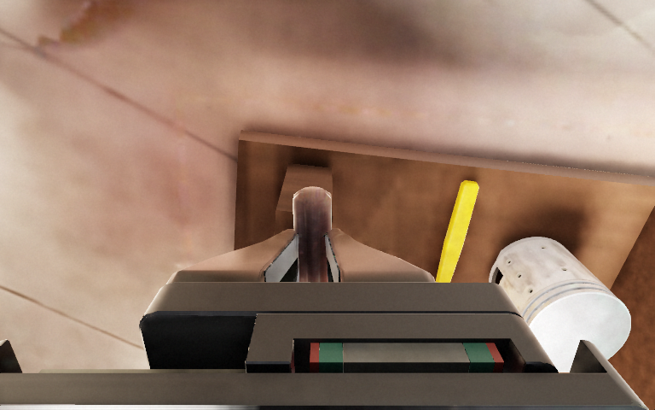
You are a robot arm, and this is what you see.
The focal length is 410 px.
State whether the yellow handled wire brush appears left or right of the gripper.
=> right
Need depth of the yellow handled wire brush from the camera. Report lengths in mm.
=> 252
